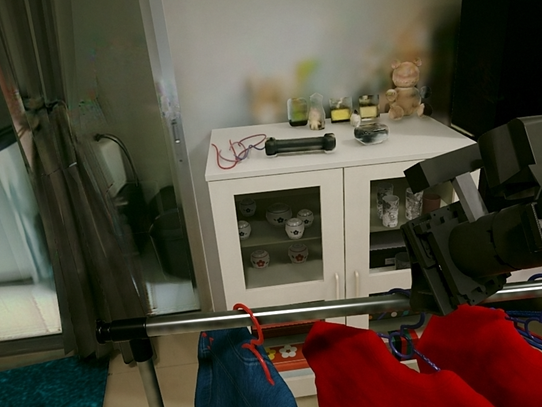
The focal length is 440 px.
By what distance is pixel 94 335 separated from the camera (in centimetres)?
174.7

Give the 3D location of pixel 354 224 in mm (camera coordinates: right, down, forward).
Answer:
(257, 66, 1345)

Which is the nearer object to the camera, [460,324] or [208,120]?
[460,324]

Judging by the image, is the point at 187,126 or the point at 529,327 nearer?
the point at 187,126

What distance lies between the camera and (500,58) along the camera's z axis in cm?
124.5

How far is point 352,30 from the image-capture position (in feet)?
5.297

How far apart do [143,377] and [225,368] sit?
14.2 cm

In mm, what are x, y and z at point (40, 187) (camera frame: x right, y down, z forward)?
(-782, -53, 1540)

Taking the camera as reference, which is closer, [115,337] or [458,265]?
[458,265]

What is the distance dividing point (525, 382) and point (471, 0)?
46.29 inches

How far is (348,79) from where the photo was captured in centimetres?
168.4

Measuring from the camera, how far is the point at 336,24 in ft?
5.257

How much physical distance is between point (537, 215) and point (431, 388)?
39.3cm

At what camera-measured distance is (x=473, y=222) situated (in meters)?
0.411

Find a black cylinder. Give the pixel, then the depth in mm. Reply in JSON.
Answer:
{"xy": [314, 144], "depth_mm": 1309}

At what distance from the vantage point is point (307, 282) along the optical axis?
1.424 meters

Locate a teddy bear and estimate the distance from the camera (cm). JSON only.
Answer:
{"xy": [406, 76], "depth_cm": 157.2}

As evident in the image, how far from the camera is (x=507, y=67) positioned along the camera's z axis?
4.066 ft

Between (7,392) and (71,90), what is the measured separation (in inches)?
47.81
